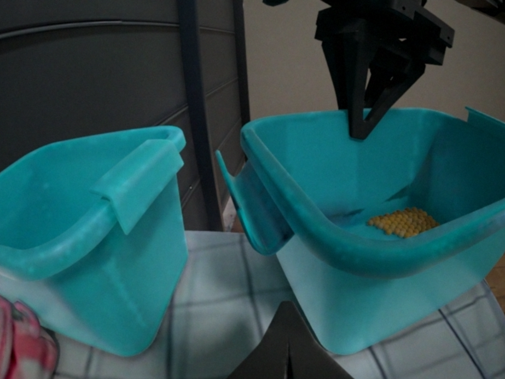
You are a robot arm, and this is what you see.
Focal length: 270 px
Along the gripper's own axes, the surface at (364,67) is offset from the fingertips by 52 mm to the right, 104 mm up and 103 mm forward.
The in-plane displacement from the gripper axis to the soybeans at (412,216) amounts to 125 mm to the right and 22 mm down.
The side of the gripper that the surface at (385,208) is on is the right.
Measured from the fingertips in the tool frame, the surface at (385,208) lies 98 mm to the right, 18 mm down and 148 mm forward.
